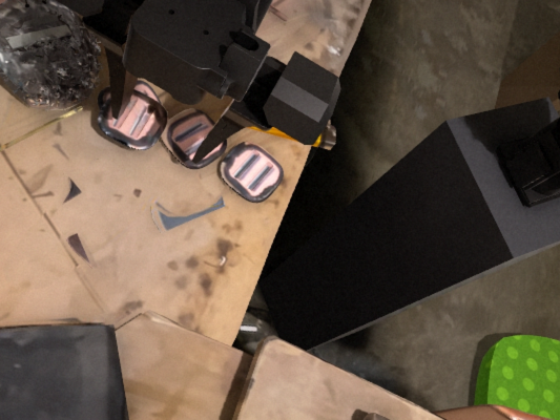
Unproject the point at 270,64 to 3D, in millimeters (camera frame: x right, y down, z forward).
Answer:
(-6, -91, 380)

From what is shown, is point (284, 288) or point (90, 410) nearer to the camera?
point (90, 410)

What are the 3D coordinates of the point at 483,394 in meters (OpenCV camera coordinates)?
(0.363, 0.329, 1.083)

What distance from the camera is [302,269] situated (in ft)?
2.993

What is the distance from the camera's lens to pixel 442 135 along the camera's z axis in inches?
22.66

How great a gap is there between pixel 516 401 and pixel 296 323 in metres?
0.433

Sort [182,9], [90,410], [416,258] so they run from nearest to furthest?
[182,9], [90,410], [416,258]

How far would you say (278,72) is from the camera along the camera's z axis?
379 mm

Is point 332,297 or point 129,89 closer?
point 129,89

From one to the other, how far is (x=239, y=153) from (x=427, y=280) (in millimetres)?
287

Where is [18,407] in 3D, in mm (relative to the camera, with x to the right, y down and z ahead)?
(-151, 114, 351)

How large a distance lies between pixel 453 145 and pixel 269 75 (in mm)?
251

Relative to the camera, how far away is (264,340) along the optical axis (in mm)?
400

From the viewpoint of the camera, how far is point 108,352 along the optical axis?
1.238ft

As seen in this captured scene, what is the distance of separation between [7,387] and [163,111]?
0.705 feet

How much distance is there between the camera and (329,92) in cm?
37.7

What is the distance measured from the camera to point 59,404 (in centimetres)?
35.7

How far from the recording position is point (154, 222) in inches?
17.04

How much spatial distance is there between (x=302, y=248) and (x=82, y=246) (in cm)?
51.4

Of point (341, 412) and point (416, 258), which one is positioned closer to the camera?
point (341, 412)

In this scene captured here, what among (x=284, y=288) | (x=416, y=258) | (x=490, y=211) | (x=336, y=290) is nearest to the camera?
(x=490, y=211)

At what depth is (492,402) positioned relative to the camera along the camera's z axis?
1.065 meters

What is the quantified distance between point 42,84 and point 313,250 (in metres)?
0.513
